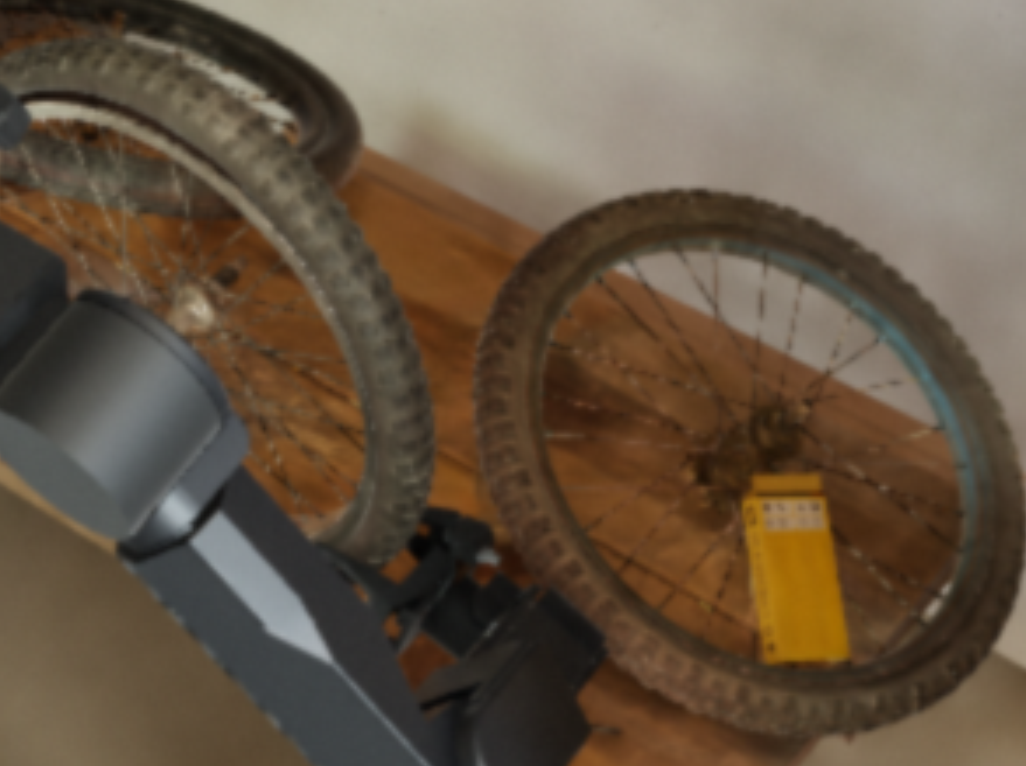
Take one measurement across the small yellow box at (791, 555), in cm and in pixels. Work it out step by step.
True span ≈ 15.3 cm
Opposite edges: (780, 475), (808, 664)
Span in pixels = √((808 - 780)² + (664 - 475)²) = 191 px
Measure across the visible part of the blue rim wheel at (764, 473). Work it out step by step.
True span ≈ 49.3 cm
Opposite edges: (535, 244), (969, 678)
Span in pixels = √((969 - 535)² + (678 - 244)²) = 614 px
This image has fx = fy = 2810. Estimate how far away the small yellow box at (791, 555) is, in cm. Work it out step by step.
Distance = focal length · true span / span in pixels = 2810 · 15.3 / 191 = 225.1 cm
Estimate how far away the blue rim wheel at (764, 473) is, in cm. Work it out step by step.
Distance = focal length · true span / span in pixels = 2810 · 49.3 / 614 = 225.6 cm
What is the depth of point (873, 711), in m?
2.207
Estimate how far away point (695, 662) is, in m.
2.166
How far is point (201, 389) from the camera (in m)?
1.684
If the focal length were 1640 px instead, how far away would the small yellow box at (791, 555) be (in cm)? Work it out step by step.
Distance = focal length · true span / span in pixels = 1640 · 15.3 / 191 = 131.4 cm
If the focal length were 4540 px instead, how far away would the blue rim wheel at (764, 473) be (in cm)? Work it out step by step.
Distance = focal length · true span / span in pixels = 4540 · 49.3 / 614 = 364.5 cm
